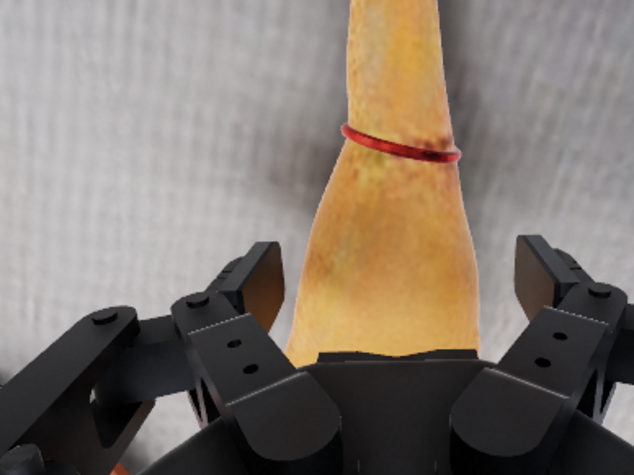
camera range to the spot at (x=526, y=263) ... 0.129 meters
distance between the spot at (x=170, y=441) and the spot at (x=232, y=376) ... 0.196 meters
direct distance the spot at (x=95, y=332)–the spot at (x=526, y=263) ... 0.111 meters
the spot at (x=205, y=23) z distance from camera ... 0.172 meters
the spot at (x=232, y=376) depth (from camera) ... 0.078 meters
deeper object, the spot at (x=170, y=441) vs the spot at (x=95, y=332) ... the spot at (x=170, y=441)
